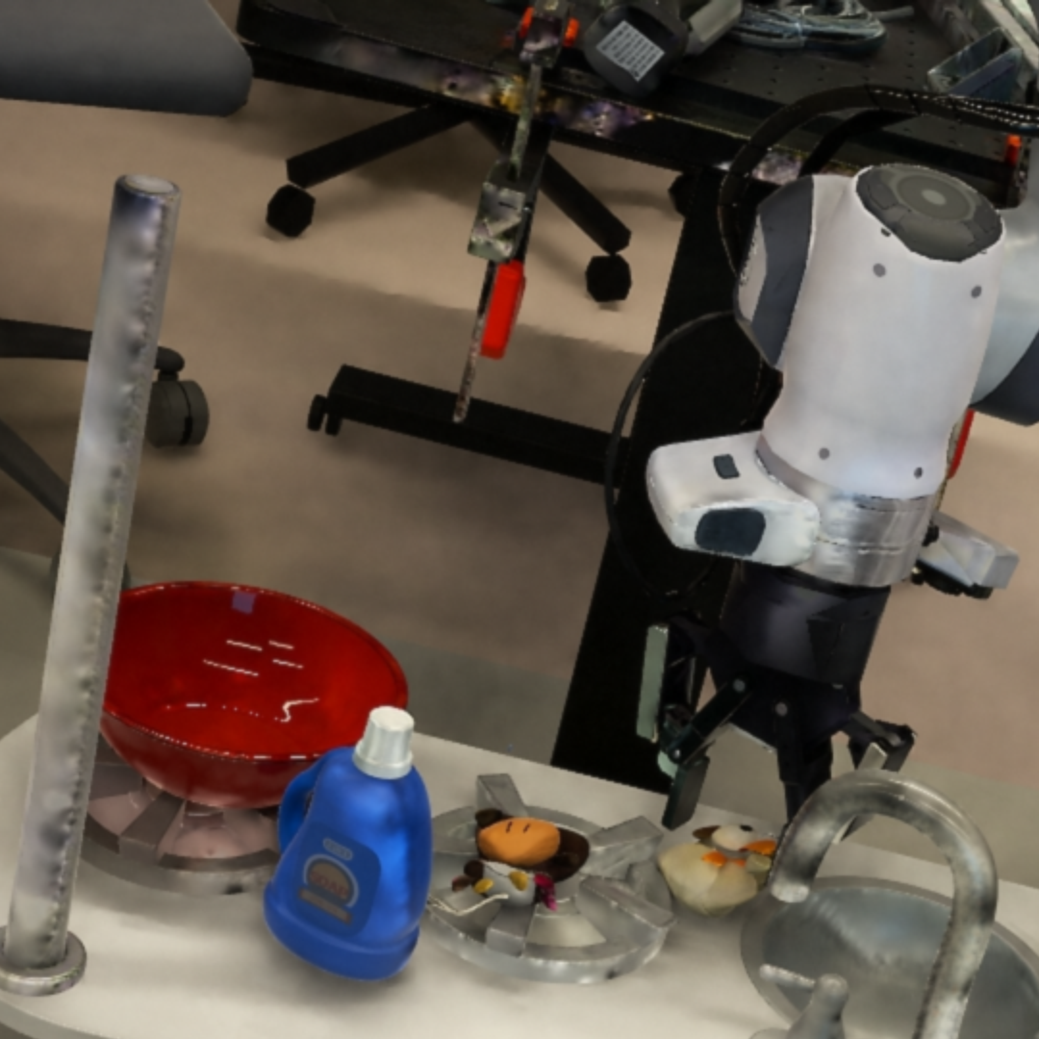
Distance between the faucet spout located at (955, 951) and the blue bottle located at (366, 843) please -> It's about 0.26 m.
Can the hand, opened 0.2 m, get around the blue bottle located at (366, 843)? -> Yep
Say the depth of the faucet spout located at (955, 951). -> I'd say 1.21 m.
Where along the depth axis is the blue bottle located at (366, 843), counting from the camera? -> About 1.22 m.
